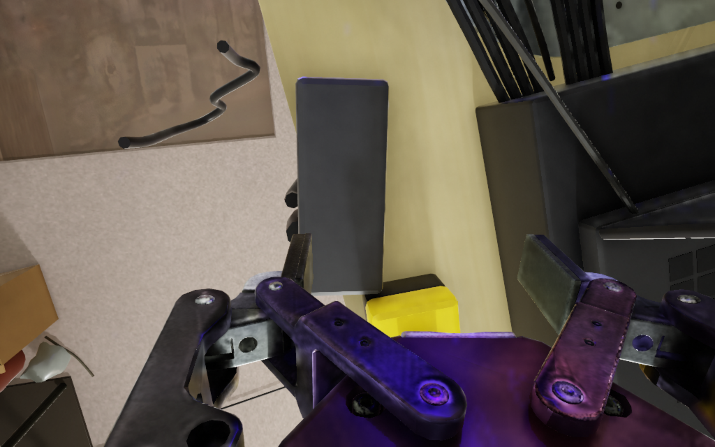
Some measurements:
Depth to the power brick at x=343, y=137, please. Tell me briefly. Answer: 0.271m, roughly.
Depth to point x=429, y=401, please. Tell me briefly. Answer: 0.070m, roughly.
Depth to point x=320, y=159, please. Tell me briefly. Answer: 0.272m, roughly.
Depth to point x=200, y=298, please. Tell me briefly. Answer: 0.105m, roughly.
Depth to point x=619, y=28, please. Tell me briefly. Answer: 0.303m, roughly.
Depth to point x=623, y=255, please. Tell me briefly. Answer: 0.239m, roughly.
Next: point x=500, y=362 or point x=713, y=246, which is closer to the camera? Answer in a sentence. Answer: It looks like point x=500, y=362 is nearer.
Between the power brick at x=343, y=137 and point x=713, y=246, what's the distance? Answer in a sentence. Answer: They're about 0.248m apart.
